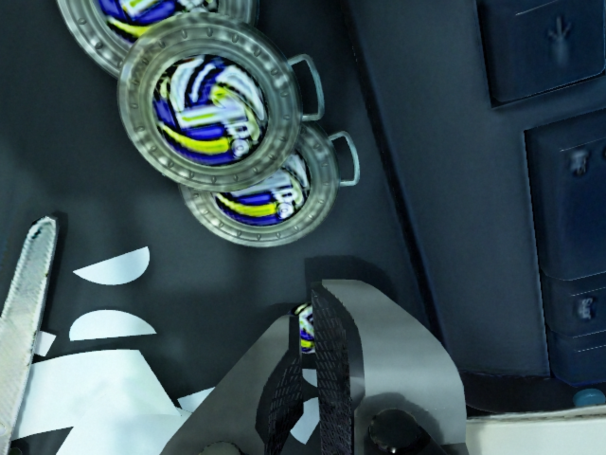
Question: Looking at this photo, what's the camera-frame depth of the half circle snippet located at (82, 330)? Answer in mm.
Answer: 128 millimetres

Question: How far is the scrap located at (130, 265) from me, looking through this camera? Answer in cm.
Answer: 11.7 centimetres

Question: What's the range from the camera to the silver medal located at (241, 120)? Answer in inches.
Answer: 3.8 inches

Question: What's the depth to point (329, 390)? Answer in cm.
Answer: 10.6 centimetres

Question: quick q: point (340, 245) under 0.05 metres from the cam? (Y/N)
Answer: N

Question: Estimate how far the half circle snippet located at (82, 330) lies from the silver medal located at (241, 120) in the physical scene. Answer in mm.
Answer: 74 millimetres

